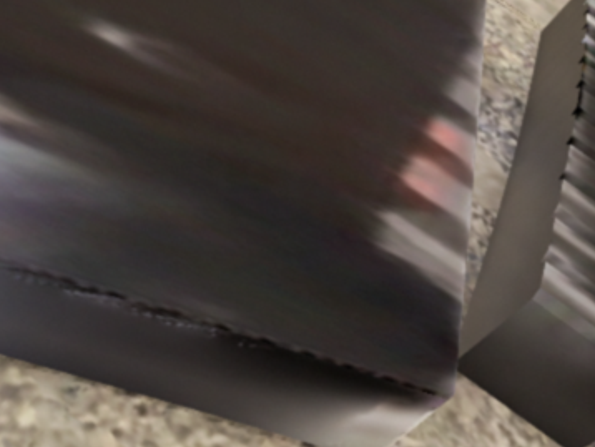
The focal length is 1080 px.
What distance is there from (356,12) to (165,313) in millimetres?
174

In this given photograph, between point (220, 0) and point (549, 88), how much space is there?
192mm

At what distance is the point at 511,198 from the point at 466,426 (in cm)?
11.4

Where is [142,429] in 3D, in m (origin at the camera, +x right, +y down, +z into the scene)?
(-0.050, 0.067, 0.347)

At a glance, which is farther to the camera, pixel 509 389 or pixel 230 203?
pixel 509 389

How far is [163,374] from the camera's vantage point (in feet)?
1.112

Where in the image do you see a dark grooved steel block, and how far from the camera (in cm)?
[567,261], 39.9 cm

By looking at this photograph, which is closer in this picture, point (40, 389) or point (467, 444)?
point (40, 389)

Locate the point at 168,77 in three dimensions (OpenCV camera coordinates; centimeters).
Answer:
(-4.4, -5.0, 36.5)

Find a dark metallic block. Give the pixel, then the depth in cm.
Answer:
[54,155], 32.5 cm

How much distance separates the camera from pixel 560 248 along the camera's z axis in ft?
1.318

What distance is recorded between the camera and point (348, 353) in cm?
33.0

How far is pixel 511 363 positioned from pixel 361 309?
0.294 ft

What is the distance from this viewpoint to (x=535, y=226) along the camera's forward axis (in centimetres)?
42.6

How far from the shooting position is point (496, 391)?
418 mm

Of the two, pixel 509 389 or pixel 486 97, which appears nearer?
pixel 509 389

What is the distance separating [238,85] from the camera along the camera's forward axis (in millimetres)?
377

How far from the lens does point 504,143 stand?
51.7 cm

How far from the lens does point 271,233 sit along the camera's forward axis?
34.5 centimetres
